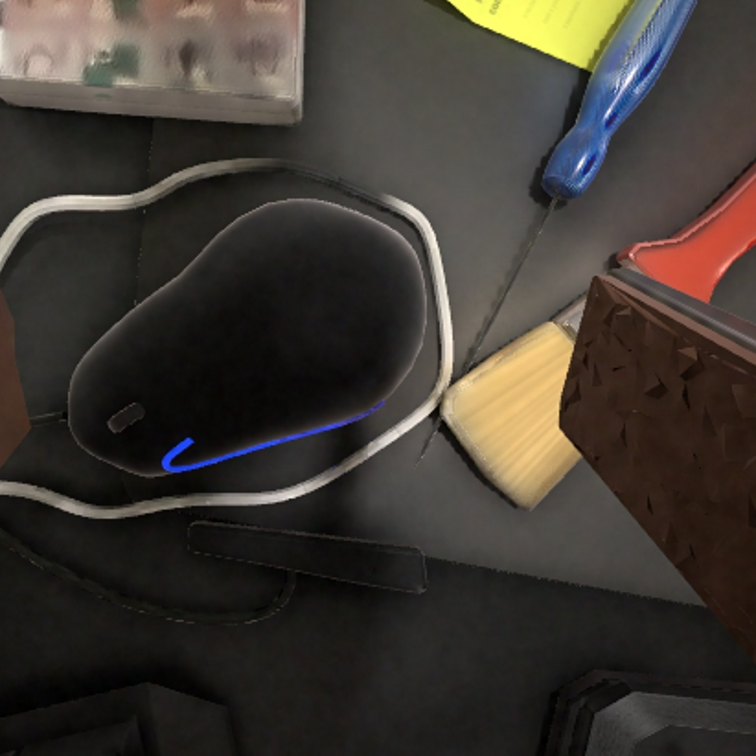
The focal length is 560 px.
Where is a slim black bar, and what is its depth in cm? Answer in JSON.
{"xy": [387, 558], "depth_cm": 17.9}
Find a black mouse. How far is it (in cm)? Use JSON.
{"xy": [291, 363], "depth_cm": 14.6}
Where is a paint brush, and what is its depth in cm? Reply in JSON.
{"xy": [712, 238], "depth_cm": 17.6}
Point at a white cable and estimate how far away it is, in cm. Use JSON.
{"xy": [2, 251], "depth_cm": 18.7}
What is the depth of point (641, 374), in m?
0.07
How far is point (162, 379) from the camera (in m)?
0.15
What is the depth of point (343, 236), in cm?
15.4
